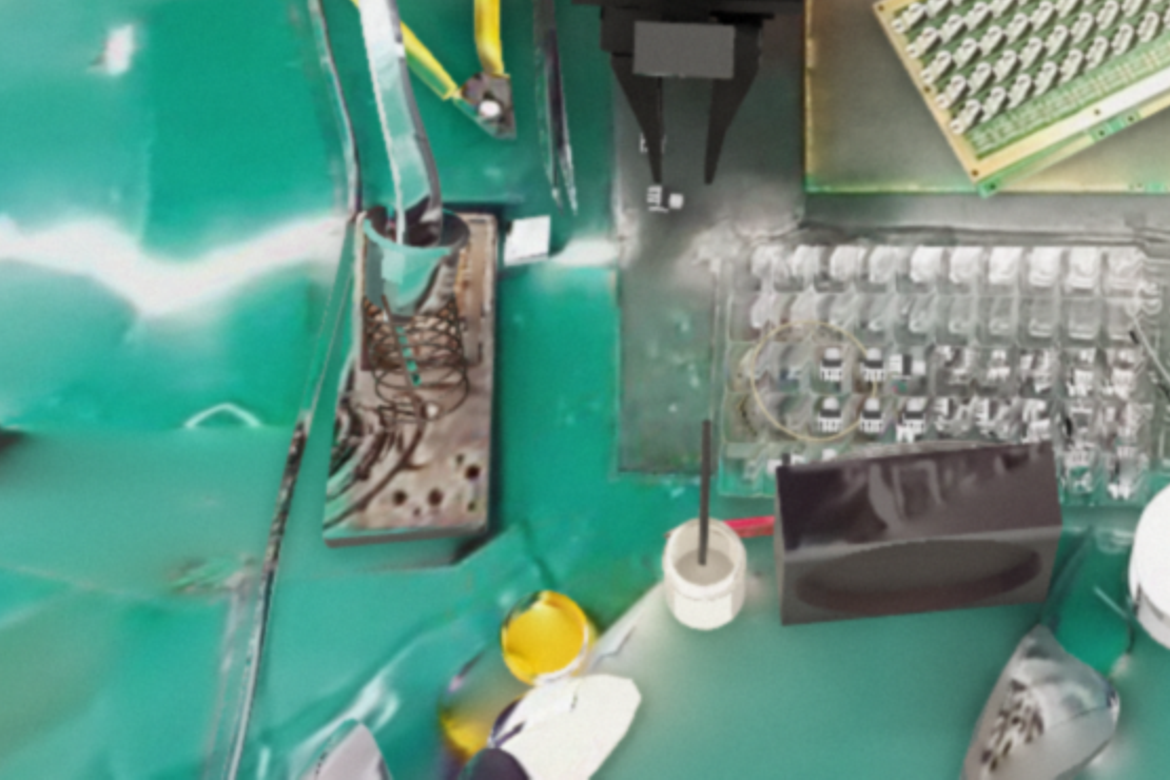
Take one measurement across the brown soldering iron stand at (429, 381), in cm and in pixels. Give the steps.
Actual span: about 7.0 cm
Endpoints: (339, 373), (493, 387)
Span in pixels = sqrt((493 - 339)^2 + (387 - 373)^2) = 155 px
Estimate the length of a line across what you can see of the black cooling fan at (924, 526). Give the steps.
Actual span: about 12.3 cm
Endpoints: (774, 540), (1060, 514)
Span in pixels = sqrt((1060 - 774)^2 + (540 - 514)^2) = 287 px
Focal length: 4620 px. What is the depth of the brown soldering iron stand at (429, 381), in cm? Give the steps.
Distance = focal length * actual span / span in pixels = 4620 * 7.0 / 155 = 208.6 cm
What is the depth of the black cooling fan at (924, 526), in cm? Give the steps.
Distance = focal length * actual span / span in pixels = 4620 * 12.3 / 287 = 198.0 cm
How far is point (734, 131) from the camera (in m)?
2.16
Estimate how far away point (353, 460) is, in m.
2.10
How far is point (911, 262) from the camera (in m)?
2.14
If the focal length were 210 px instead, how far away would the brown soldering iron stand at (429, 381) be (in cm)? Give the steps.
Distance = focal length * actual span / span in pixels = 210 * 7.0 / 155 = 9.5 cm
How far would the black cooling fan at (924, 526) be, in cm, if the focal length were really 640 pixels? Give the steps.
Distance = focal length * actual span / span in pixels = 640 * 12.3 / 287 = 27.4 cm
